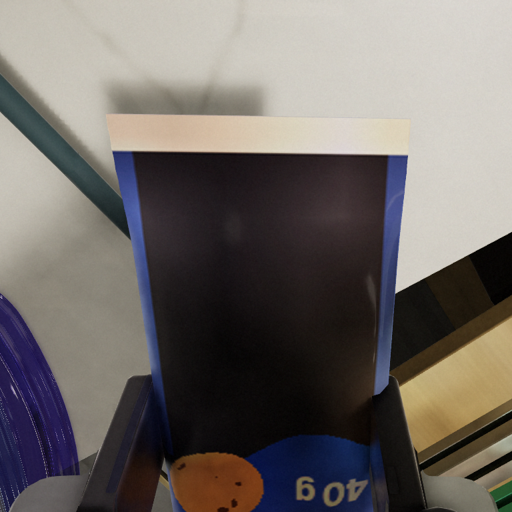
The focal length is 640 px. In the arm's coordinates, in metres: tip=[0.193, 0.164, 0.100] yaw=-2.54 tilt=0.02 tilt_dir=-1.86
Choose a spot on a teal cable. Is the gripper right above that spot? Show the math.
Teal cable: at (66, 161)
Going straight down, the gripper lands at: (286, 227)
Error right in the picture ≈ -0.062 m
Error up in the picture ≈ 0.038 m
Picture right, in the arm's axes = (cos(yaw), sin(yaw)) = (cos(-2.54), sin(-2.54)) = (-0.824, -0.566)
Picture up, in the arm's axes = (-sin(yaw), cos(yaw)) = (0.566, -0.824)
Move = error right × picture right + error up × picture up = -0.062 × (-0.824, -0.566) + 0.038 × (0.566, -0.824) = (0.073, 0.004) m
New position = tip + move = (0.193, 0.164) + (0.073, 0.004) = (0.266, 0.168) m
Length of the move = √(0.073² + 0.004²) = 0.073 m
Lined up (within 0.02 m)? 0.073 ≥ 0.02, so no
